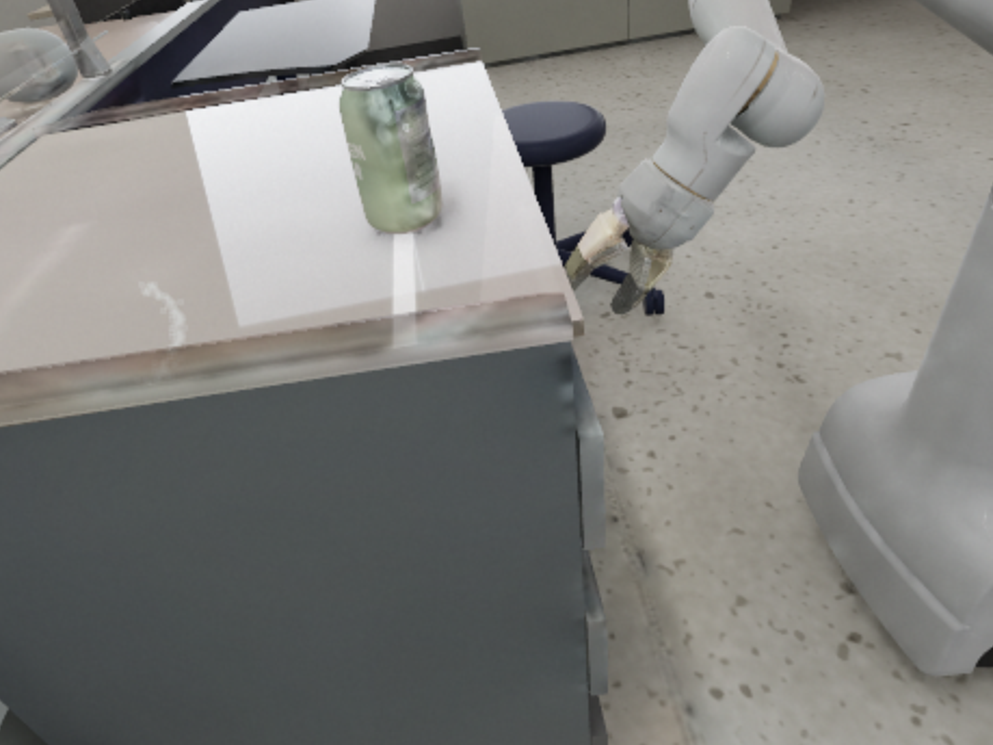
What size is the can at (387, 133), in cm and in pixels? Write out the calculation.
Physical span ≈ 13.2 cm
Edges: (375, 65), (406, 233)
Apparent span = √((406 − 375)² + (233 − 65)²) = 171 px
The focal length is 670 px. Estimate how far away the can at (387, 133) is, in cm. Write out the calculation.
Distance from the camera = focal length × physical span ÷ apparent span = 670 × 13.2 ÷ 171 = 51.7 cm
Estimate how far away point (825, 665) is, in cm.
102.3
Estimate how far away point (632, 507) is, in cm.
130.5
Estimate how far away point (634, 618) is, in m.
1.127
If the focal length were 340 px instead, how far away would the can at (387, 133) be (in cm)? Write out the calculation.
Distance from the camera = focal length × physical span ÷ apparent span = 340 × 13.2 ÷ 171 = 26.2 cm
